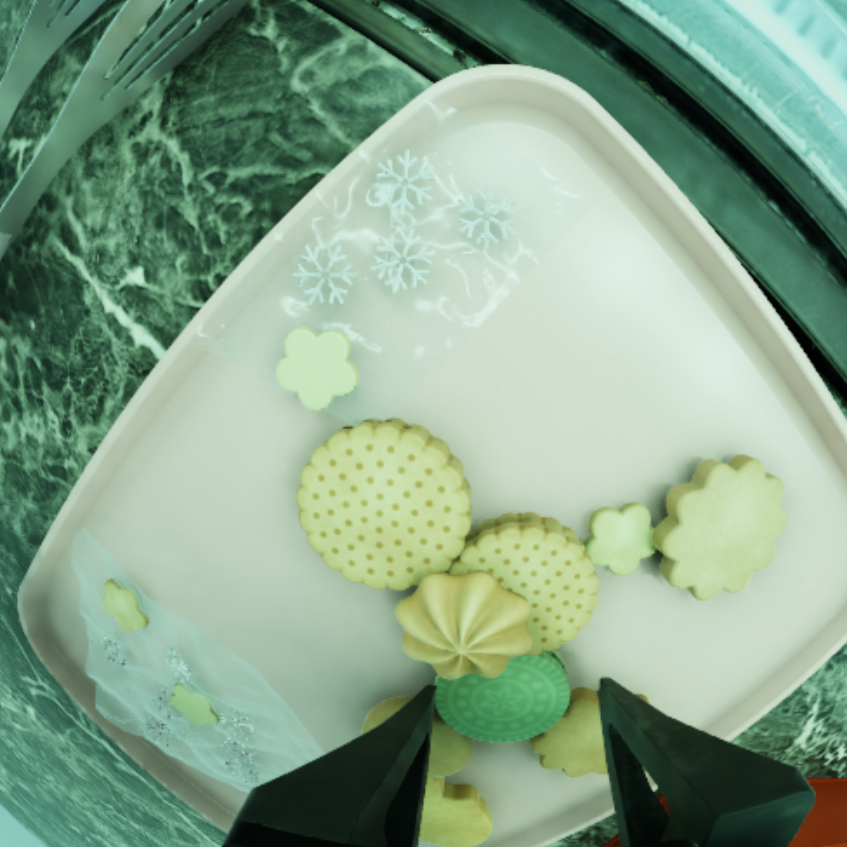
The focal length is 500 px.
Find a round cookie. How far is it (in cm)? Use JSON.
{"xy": [382, 504], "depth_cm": 11.8}
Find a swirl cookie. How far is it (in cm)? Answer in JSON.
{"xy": [490, 615], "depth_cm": 11.0}
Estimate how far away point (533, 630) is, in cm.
12.0
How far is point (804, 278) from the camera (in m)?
0.131
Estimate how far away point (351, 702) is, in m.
0.134
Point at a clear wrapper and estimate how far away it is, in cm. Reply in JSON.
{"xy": [334, 256], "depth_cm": 11.2}
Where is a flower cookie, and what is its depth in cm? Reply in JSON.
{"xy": [722, 538], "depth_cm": 12.0}
